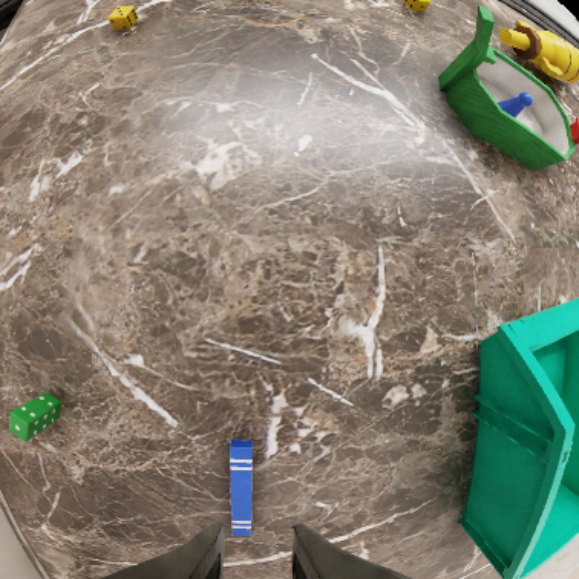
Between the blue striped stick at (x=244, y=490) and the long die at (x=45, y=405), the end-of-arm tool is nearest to the blue striped stick.
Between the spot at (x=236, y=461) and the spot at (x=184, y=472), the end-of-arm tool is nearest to the spot at (x=236, y=461).
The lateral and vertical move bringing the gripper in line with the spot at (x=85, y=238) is 3.8 inches to the left and 5.3 inches up.
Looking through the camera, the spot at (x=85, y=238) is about 5.6 inches away.
